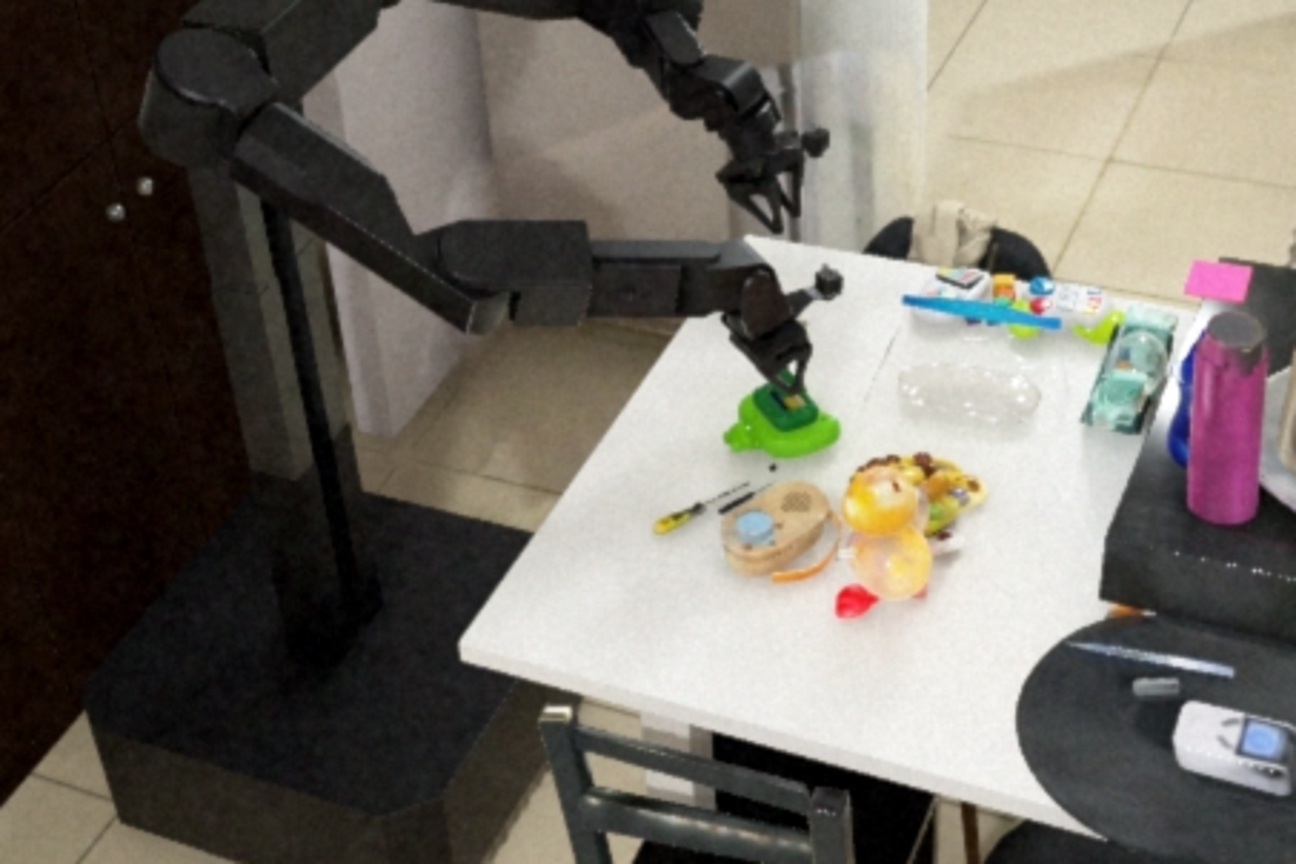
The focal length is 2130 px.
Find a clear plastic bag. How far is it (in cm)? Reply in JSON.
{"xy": [1005, 361], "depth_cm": 253.6}
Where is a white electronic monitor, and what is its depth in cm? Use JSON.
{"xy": [1271, 745], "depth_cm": 204.1}
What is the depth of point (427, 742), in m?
2.968
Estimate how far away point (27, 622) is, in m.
3.236
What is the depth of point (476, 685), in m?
3.048
